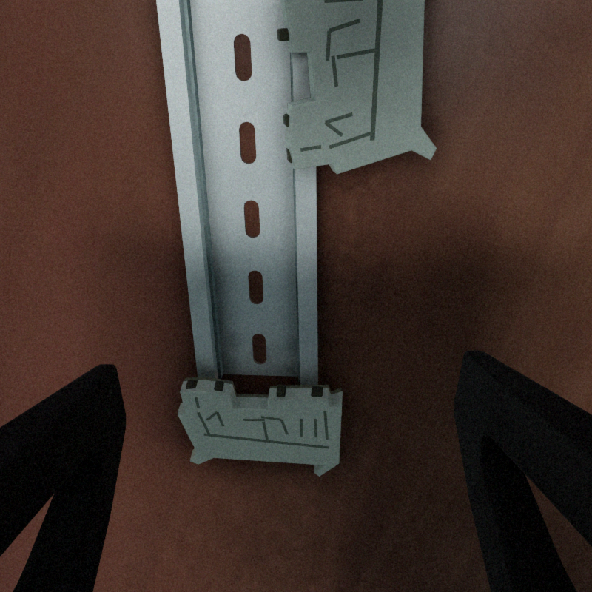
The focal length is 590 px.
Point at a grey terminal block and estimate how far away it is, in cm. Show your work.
Location: (259, 425)
Opposite edges: (181, 421), (340, 431)
Apparent size = √((340 - 181)² + (431 - 421)²) = 159 px
Actual size ≈ 4.6 cm
Depth = focal length · actual size / apparent size = 590 · 4.6 / 159 = 17.1 cm
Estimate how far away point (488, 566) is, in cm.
9.1
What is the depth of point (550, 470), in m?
0.070
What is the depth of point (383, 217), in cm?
15.3
